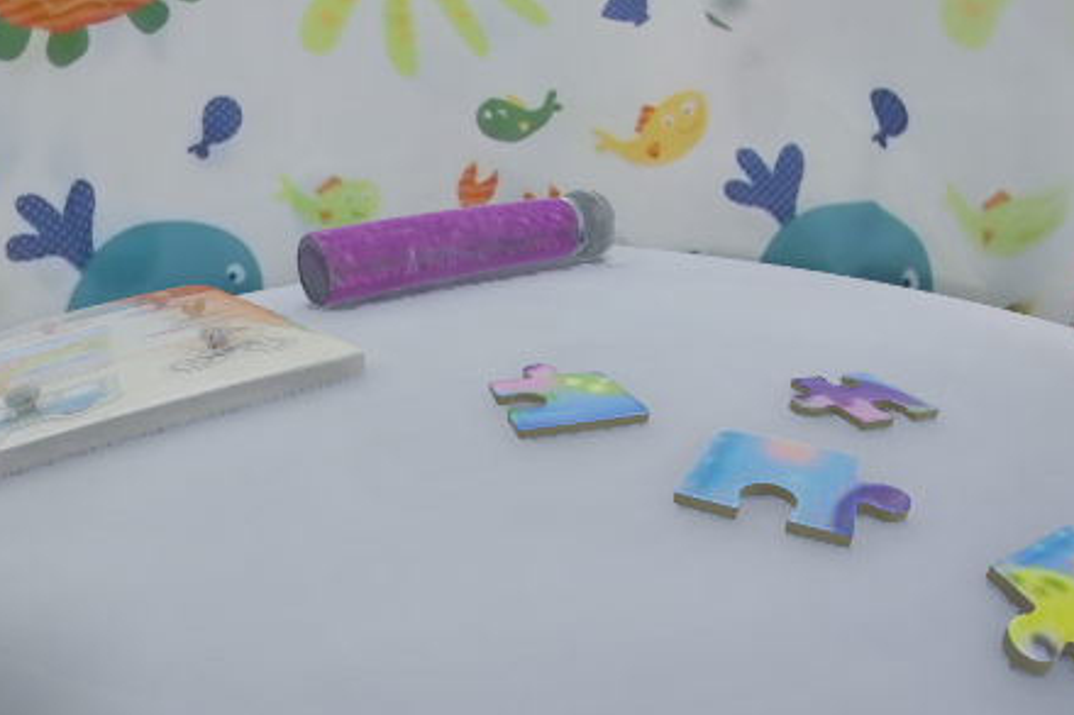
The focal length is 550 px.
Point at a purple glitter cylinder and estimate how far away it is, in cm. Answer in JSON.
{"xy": [340, 279], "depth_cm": 24.6}
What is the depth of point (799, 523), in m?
0.07
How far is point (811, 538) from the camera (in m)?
0.07
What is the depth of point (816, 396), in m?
0.11
